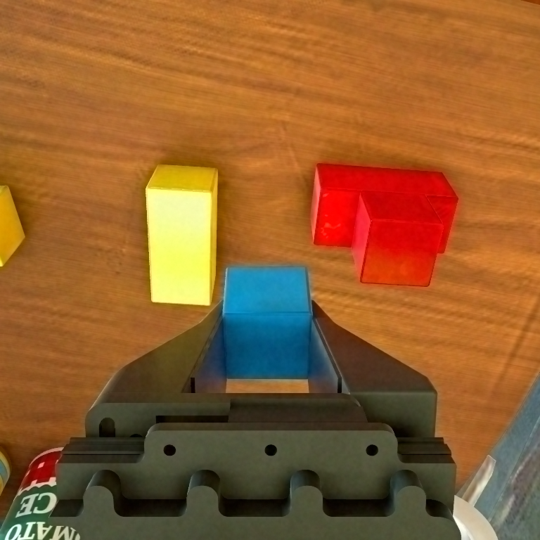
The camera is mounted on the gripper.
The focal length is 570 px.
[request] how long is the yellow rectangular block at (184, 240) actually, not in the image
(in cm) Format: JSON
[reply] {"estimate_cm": 6.6}
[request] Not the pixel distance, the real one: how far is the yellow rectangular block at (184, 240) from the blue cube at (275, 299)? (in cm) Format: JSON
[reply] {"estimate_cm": 8.8}
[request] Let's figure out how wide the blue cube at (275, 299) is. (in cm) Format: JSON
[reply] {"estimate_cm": 2.8}
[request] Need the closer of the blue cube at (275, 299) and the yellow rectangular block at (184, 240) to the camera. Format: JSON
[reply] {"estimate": "blue cube"}
